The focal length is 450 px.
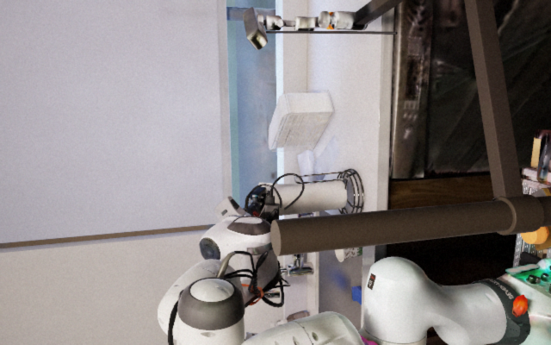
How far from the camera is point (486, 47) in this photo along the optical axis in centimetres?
52.8

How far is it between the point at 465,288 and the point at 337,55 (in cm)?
95.3

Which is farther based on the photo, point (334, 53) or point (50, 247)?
point (50, 247)

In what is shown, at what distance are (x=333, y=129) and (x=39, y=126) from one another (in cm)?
107.1

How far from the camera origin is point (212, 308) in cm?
67.3

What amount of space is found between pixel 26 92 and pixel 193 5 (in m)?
0.688

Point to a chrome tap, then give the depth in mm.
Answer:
(300, 270), 1872 mm

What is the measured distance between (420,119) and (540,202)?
0.835 meters

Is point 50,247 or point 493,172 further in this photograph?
point 50,247

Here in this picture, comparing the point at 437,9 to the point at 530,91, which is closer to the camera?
the point at 437,9

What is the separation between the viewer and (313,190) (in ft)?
4.652

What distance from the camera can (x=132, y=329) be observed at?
181.4 centimetres

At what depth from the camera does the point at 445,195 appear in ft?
4.683

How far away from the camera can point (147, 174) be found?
1791mm

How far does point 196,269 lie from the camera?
862 mm

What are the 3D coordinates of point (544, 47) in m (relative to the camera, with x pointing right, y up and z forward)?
(0.847, 0.395, 1.425)

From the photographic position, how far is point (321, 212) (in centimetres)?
184.3

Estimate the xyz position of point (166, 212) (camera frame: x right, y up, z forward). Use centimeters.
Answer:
(-44.2, -16.2, 183.6)
